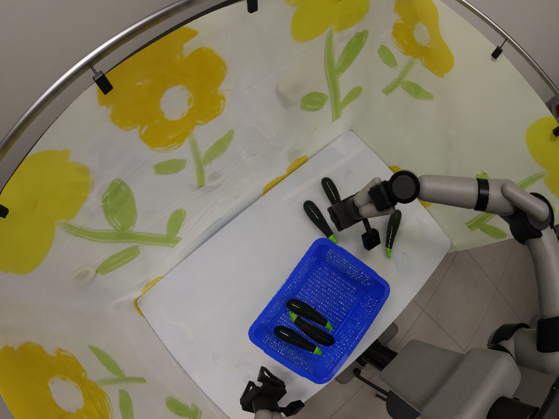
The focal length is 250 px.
> Of the surface at (547, 269) and the eggplant seen at (325, 185), which one is farther from the camera? Answer in a sentence.
In terms of distance to the camera, between the eggplant seen at (325, 185) and the surface at (547, 269) the larger belongs to the eggplant seen at (325, 185).
> Tell me: the blue plastic basket seen at (383, 289) or the surface at (464, 318), which is nearer the camera? Answer in a sentence.
Between the blue plastic basket seen at (383, 289) and the surface at (464, 318), the one that comes first in depth is the blue plastic basket seen at (383, 289).
> What is the Euclidean distance between the eggplant seen at (325, 185) and the blue plastic basket seen at (383, 289)? Answer in a sentence.
A straight line from the eggplant seen at (325, 185) to the blue plastic basket seen at (383, 289) would be 38.8cm long.
> Work out how much farther the surface at (271, 236) lies from the camera than the surface at (286, 360) does. Answer in a sentence.
The range offset of the surface at (271, 236) beyond the surface at (286, 360) is 21.1cm.
> Guess how far the surface at (418, 243) is from the lens. Tell me briefly.
The surface at (418, 243) is at a depth of 80.4cm.
